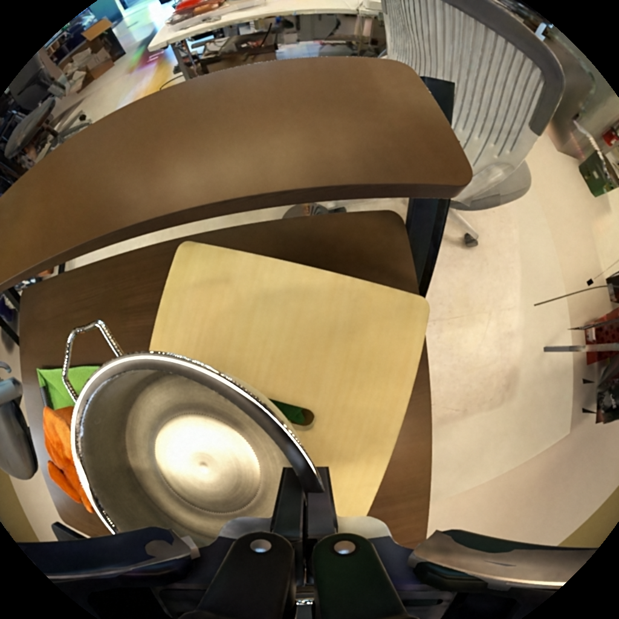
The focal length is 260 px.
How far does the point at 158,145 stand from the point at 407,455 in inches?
13.42

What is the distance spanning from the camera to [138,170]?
126 millimetres

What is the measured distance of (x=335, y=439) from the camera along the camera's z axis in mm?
121

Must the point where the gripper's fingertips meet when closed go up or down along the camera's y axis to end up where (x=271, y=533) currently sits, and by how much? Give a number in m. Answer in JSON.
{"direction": "up", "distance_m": 0.019}

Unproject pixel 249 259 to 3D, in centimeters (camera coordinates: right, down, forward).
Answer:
(-3.2, -2.7, 13.3)

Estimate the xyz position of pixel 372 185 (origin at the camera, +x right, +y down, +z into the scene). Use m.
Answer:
(0.033, -0.064, 0.121)

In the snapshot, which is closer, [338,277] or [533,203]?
[338,277]

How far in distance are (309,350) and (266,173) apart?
95mm

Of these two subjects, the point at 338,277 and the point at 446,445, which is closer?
the point at 338,277

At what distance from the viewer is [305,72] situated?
5.35 inches

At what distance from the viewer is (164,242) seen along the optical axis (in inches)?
9.99

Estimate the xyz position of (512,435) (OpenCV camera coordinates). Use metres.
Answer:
(0.983, 0.611, 0.875)

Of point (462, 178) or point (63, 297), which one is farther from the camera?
point (63, 297)

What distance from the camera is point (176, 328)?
0.13 metres

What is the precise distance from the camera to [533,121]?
0.20 meters

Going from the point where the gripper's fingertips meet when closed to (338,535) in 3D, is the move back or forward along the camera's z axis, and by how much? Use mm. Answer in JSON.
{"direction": "back", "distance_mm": 38}

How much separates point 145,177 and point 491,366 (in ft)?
4.09

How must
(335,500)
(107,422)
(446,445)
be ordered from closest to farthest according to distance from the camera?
1. (107,422)
2. (335,500)
3. (446,445)

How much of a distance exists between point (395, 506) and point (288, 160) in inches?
12.76

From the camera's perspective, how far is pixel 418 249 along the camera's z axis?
0.27 meters

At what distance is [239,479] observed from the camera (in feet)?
0.28

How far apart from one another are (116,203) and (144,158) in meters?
0.04

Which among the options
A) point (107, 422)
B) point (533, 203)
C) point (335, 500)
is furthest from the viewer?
point (533, 203)

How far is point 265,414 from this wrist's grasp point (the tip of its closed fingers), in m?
0.04

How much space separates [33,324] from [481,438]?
58.43 inches

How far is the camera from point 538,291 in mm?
956

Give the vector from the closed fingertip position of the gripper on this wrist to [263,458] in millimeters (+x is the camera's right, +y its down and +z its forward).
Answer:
(-16, -6, 11)
